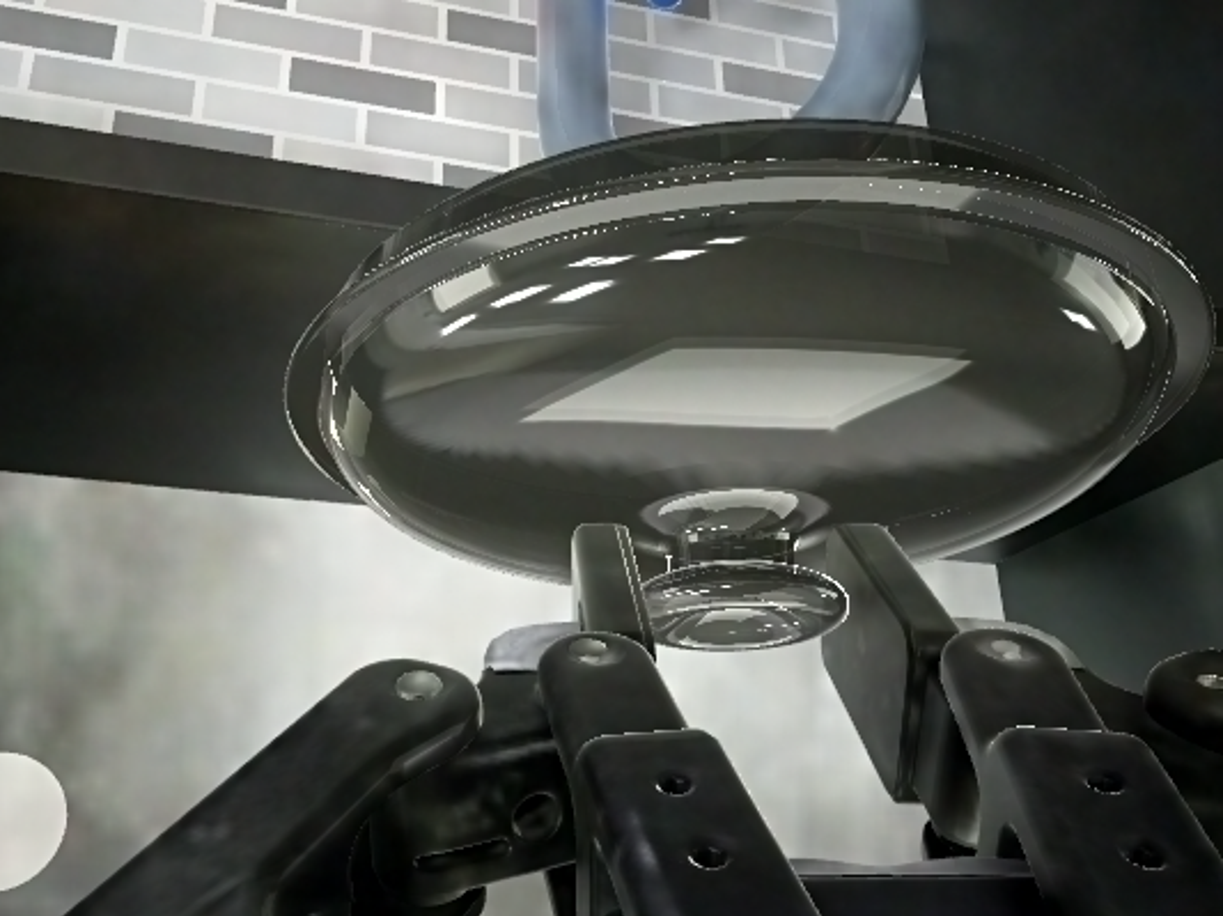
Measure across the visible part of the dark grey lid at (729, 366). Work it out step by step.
Actual span ≈ 9.7 cm
Endpoints: (411, 536), (1081, 179)
Apparent span = √((1081 − 411)² + (536 − 179)²) = 759 px
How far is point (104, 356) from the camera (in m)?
0.227
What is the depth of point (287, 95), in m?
0.341
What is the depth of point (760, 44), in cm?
39.5
